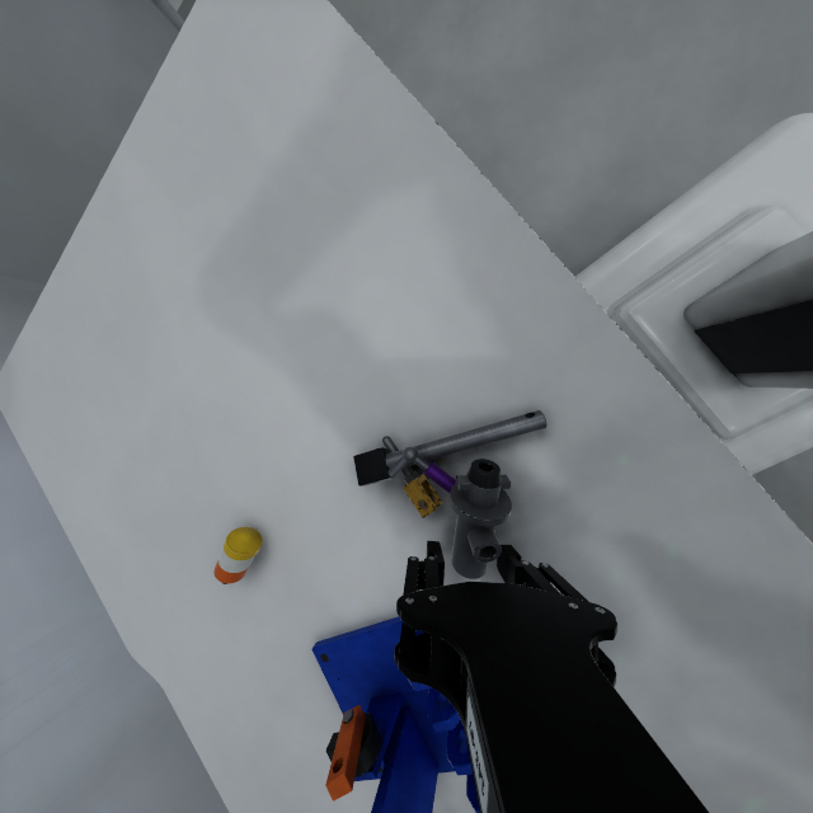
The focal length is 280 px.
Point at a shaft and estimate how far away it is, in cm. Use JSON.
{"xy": [492, 436], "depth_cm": 17.6}
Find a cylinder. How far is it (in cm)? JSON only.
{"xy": [477, 530], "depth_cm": 16.2}
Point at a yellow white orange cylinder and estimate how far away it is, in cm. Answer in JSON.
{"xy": [235, 565], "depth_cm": 23.7}
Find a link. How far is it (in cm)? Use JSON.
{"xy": [438, 474], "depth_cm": 18.1}
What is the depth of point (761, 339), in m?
0.374
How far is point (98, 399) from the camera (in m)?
0.315
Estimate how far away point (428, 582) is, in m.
0.137
